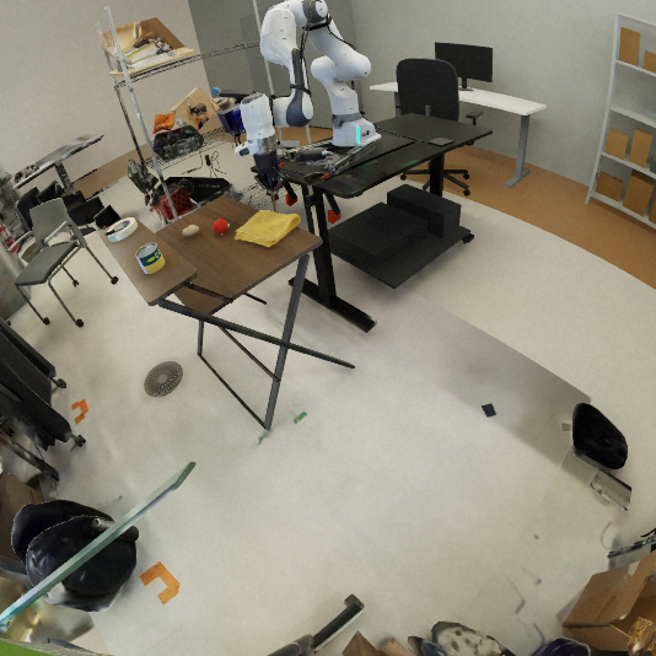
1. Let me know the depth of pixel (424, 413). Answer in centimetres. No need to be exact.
Around 139cm.
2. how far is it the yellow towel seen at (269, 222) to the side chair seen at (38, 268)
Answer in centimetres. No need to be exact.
Around 192cm.
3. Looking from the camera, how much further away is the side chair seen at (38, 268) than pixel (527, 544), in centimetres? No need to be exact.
Around 89cm.
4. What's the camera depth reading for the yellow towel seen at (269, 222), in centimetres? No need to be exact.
Around 113cm.
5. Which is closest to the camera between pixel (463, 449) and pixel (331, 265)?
Pixel (463, 449).
